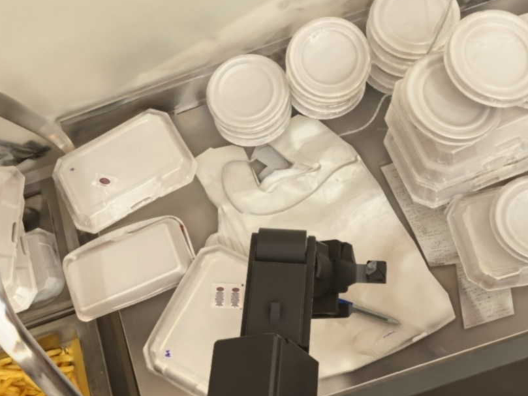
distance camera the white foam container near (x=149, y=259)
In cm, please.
110.9 cm

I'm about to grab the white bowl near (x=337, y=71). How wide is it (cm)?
13.7 cm

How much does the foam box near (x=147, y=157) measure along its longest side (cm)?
22.9 cm

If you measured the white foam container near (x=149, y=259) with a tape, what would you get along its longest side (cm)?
21.2 cm

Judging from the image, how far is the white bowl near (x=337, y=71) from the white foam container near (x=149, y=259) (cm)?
43.0 cm

